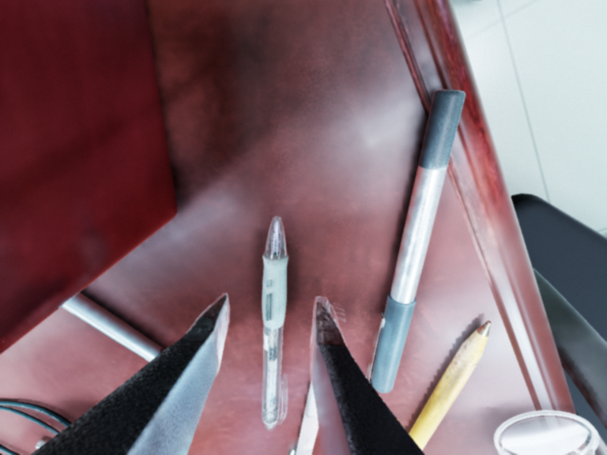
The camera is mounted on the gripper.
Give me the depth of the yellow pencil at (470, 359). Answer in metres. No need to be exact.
Roughly 0.13 metres.
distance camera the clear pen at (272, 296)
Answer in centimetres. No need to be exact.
Roughly 13 centimetres.
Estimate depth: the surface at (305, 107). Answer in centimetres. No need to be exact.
Roughly 10 centimetres.
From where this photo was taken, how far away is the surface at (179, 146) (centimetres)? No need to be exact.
Roughly 12 centimetres.
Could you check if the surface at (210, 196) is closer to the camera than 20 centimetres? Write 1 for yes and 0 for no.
1
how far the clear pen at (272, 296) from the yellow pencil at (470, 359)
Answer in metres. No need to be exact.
Roughly 0.09 metres.
